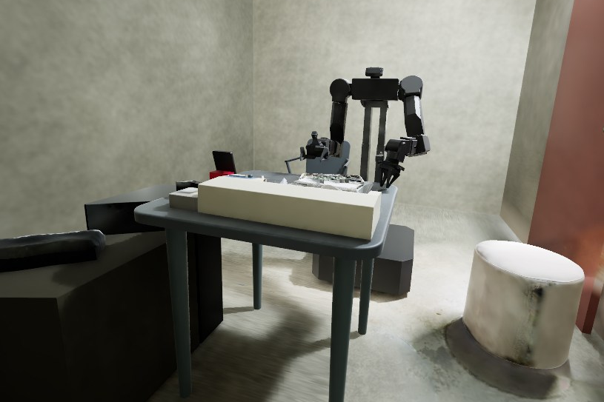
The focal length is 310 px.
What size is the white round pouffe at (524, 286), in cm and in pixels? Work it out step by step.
True size ≈ 54.2 cm
Edges: (509, 361), (533, 245)
Size in the image = √((533 - 509)² + (361 - 245)²) = 118 px
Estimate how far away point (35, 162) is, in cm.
178.3
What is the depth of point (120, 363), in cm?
99.8
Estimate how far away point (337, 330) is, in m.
0.884
